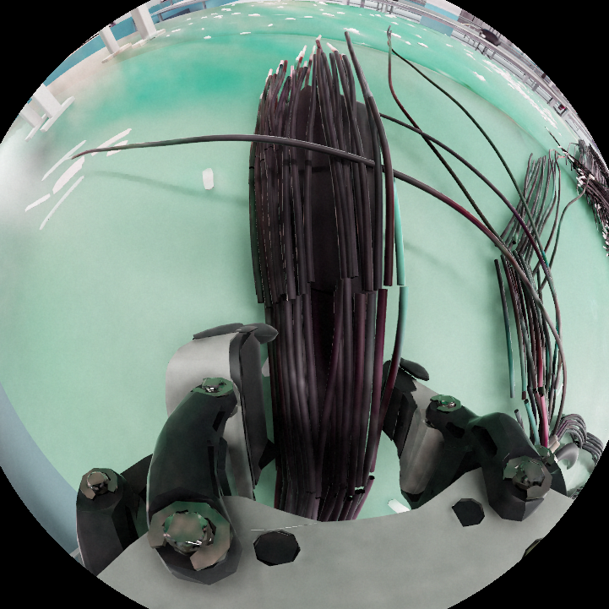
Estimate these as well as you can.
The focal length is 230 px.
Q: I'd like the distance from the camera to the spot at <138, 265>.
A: Approx. 11.4 cm
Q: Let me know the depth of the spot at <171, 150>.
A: Approx. 12.9 cm
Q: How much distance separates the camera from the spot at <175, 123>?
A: Approx. 13.5 cm
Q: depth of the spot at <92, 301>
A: Approx. 11.0 cm
